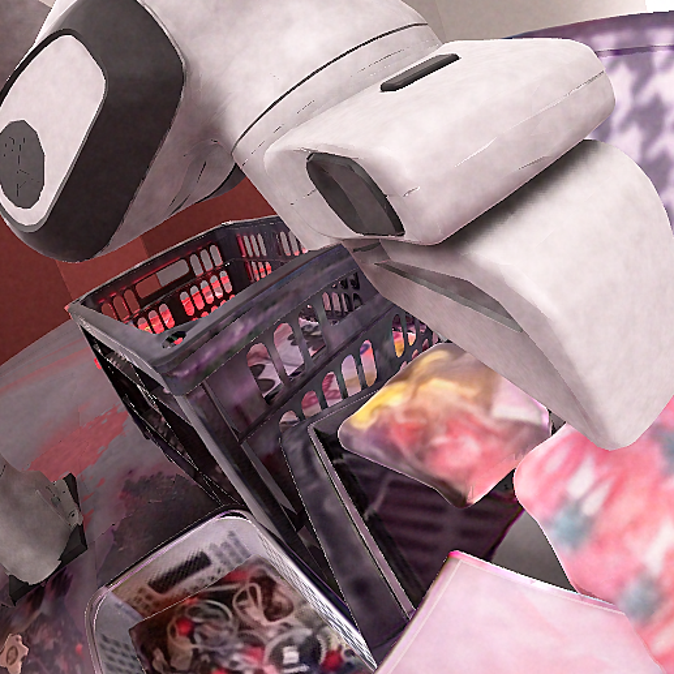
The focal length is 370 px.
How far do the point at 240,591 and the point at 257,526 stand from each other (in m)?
0.074

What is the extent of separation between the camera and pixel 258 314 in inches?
8.19

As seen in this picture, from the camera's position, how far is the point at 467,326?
124mm

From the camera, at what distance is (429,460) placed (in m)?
0.144

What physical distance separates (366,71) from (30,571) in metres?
0.626

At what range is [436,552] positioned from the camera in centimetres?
13.9

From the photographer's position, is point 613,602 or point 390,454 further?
point 390,454

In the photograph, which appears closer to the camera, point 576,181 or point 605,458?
point 576,181

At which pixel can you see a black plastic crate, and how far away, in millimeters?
(166, 399), 278 millimeters

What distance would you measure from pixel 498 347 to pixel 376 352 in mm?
206

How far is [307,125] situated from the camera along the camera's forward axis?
0.277ft

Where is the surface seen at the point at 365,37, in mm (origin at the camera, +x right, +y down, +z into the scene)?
(6, -80, 77)

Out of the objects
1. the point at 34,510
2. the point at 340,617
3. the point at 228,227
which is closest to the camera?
the point at 340,617

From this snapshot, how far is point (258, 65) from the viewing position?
3.25 inches

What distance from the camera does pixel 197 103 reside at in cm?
9.3

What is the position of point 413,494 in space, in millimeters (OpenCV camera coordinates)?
(38, 79, 171)

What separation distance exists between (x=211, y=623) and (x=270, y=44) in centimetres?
36.7

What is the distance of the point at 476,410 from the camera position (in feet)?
0.469
